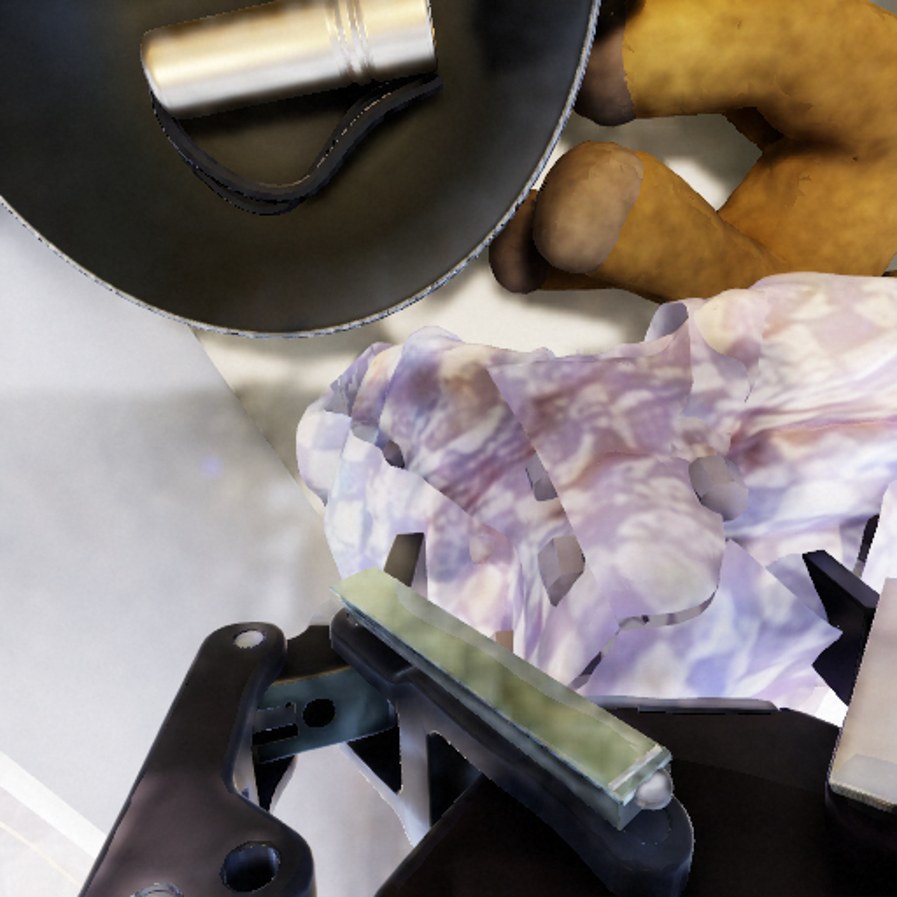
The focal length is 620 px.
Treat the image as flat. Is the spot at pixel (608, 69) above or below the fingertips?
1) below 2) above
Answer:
2
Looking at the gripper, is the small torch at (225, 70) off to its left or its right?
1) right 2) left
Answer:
2
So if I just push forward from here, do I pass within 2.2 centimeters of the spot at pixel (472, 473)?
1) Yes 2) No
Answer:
2
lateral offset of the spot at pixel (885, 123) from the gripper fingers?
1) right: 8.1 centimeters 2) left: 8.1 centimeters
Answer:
1
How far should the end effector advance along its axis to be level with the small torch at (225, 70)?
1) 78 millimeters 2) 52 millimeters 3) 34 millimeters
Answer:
2
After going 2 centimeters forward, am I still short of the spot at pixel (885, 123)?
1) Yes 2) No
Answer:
1
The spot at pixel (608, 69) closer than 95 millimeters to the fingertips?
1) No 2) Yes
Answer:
1
